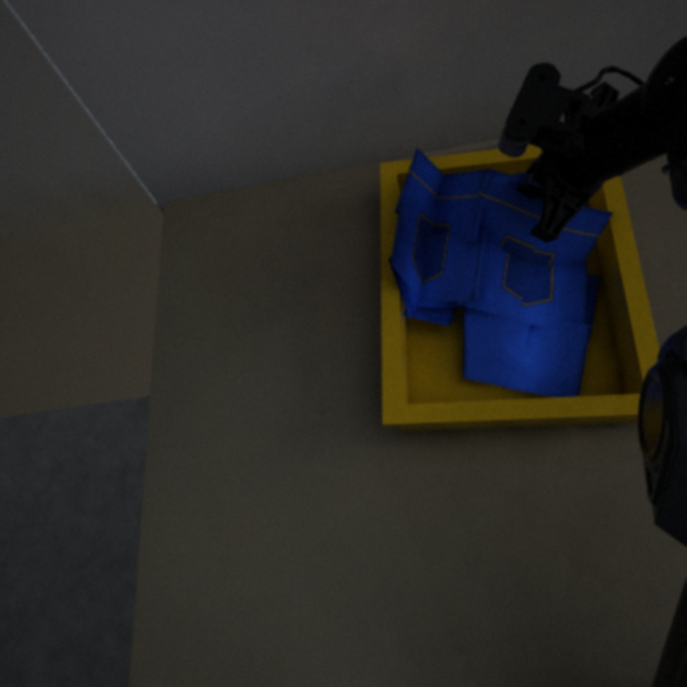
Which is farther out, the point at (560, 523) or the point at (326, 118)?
The point at (326, 118)
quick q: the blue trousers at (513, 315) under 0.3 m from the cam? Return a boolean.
False
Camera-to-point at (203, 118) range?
Roughly 0.806 m
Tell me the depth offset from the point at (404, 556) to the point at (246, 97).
Roughly 0.125 m
